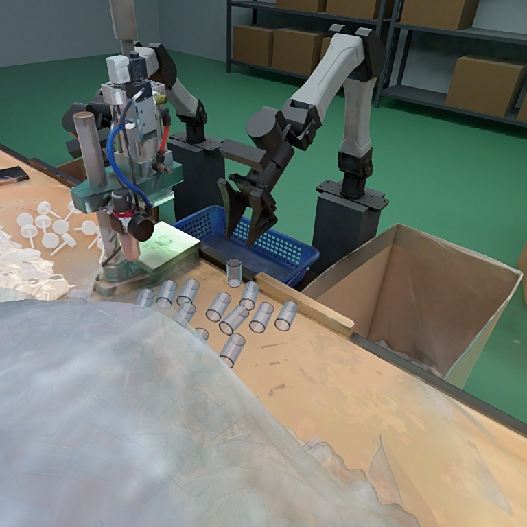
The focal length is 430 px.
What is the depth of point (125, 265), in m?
0.829
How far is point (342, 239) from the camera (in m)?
1.219
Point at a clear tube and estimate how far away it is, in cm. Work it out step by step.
Pixel: (233, 272)
Edges: (233, 257), (233, 287)
Apparent size = 287 - 257 = 30 px
True size: about 6.1 cm
Distance = focal length * true size / apparent size = 430 * 6.1 / 30 = 87.4 cm
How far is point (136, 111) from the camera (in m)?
0.662
